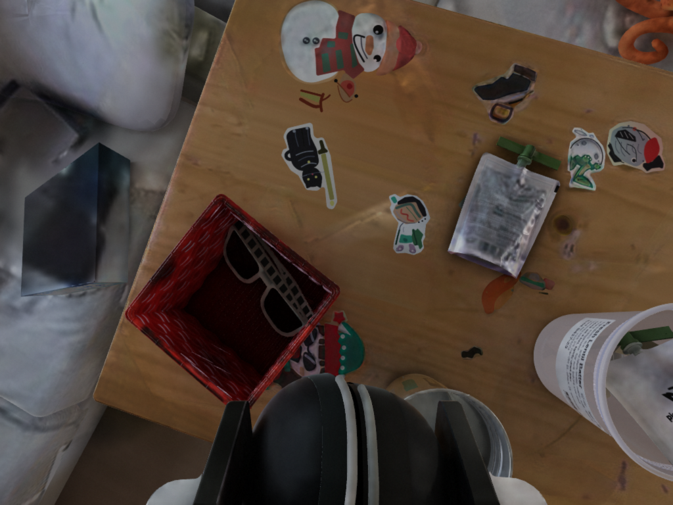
**Question:** Tell me the distance from the viewpoint to the food pouch seen at <499, 185>.
**Answer:** 41.2 centimetres

**Question:** Judging from the image, how far is the dark blue box seen at <89, 221> from the food pouch seen at <499, 185>?
**Answer:** 85.4 centimetres

**Question:** The point at <453, 194> — depth?
**Answer:** 42.8 centimetres

**Question:** Is the distance from the camera to the point at <550, 139> smaller than the distance from the camera to the dark blue box seen at <89, 221>? Write 1 for yes and 0 for no.
**Answer:** 1

**Question:** If I'm looking through this camera, how far away is the sunglasses seen at <280, 292>?
**Answer:** 38.1 centimetres

**Question:** In three-dimensional space, how far apart are the sunglasses seen at <280, 292> and the point at <198, 425>?
**Answer:** 16.6 centimetres

**Question:** Please report the distance between the lens and the point at <367, 405>.
**Answer:** 11.2 centimetres

